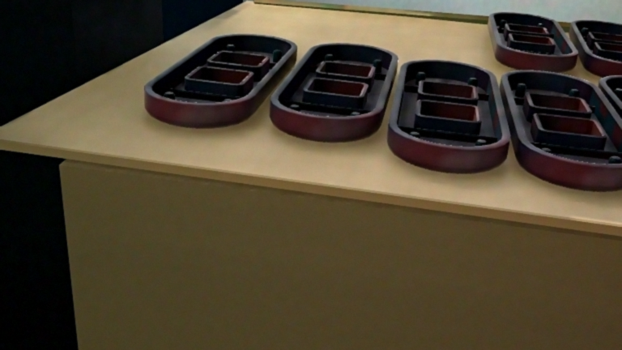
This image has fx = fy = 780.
Which one is farther, camera-wise: the point at x=477, y=322 or the dark oval tray at x=342, y=111?
Answer: the dark oval tray at x=342, y=111
Find the distance between the point at x=477, y=322 and the dark oval tray at x=342, y=111. [mm]
Answer: 109 millimeters
How far is the point at x=193, y=210 from me, looking through this camera (mm)?
Answer: 289 millimeters
I want to know how far the point at x=107, y=300 is from the camera. [mm]
Answer: 313 millimeters
Which one's nearer, the point at x=326, y=84 or the point at x=471, y=345?
Answer: the point at x=471, y=345
Kindly provide the distance between the point at x=18, y=39 and the point at x=326, y=84. [mm]
Answer: 195 millimeters
